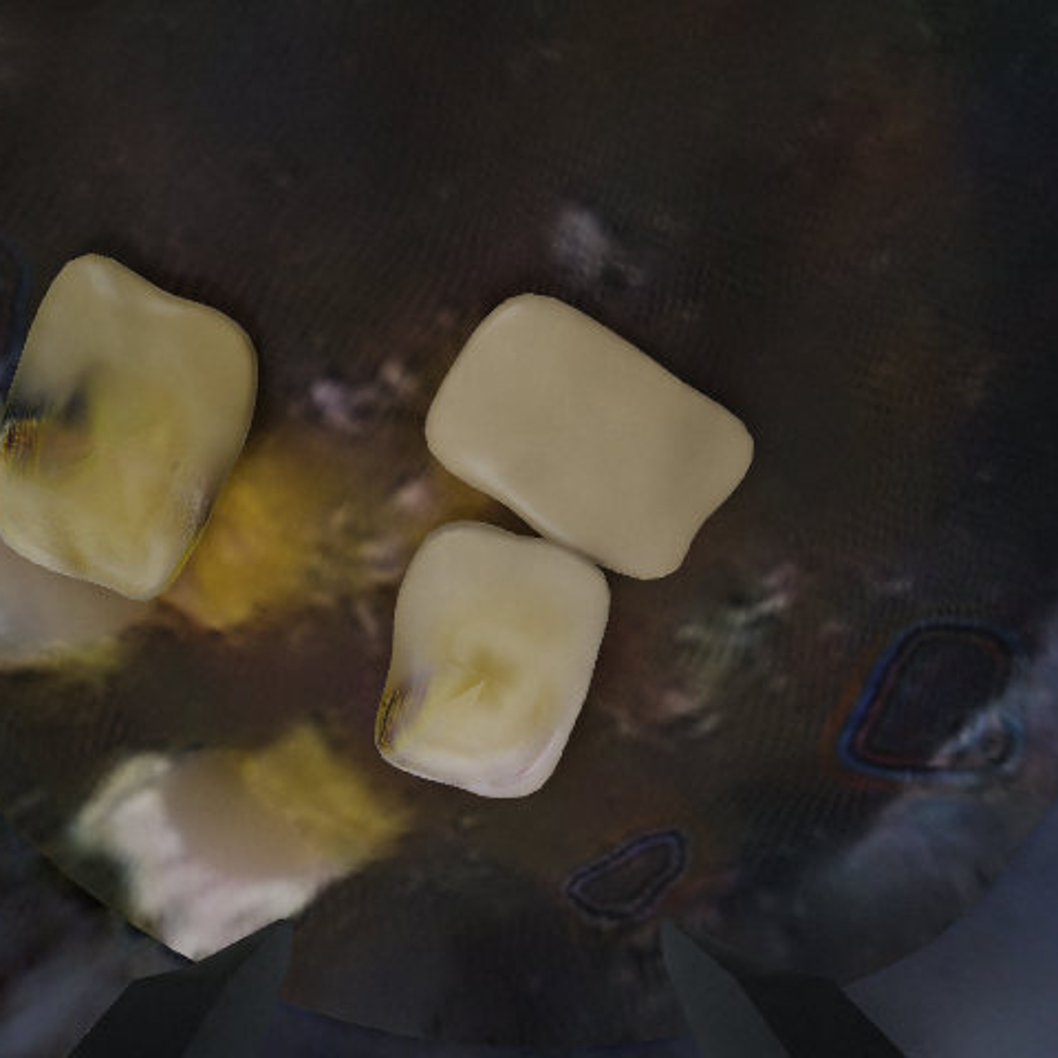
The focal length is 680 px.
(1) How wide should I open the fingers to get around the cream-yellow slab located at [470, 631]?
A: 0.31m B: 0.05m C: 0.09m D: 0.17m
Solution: B: 0.05m
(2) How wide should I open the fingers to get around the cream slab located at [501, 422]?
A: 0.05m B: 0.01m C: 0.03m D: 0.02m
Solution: A: 0.05m
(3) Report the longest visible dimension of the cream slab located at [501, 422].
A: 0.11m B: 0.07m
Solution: B: 0.07m
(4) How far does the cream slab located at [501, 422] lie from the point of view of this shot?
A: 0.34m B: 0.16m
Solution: B: 0.16m
